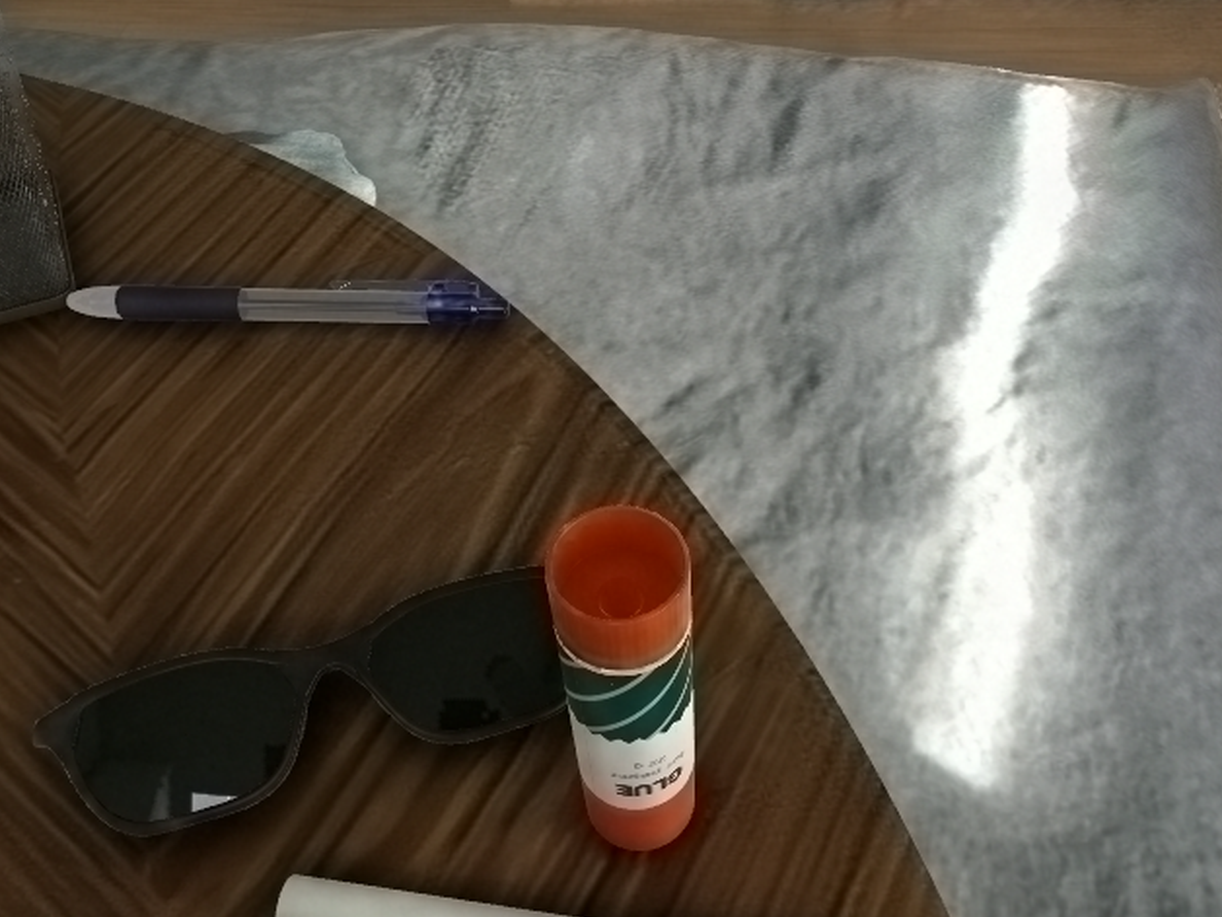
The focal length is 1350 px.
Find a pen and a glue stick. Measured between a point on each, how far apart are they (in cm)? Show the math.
Pen: at (464, 308), depth: about 41.6 cm
Glue stick: at (646, 760), depth: about 28.0 cm
Gap across the image: about 12.9 cm
Depth gap = 41.6 - 28.0 = 13.6 cm
Distance = sqrt(gap across the image^2 + depth gap^2) = sqrt(12.9^2 + 13.6^2) = 18.7 cm
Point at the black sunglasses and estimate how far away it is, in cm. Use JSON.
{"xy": [135, 746], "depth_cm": 31.9}
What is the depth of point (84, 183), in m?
0.47
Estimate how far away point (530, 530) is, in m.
0.38
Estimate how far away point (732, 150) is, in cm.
124.3
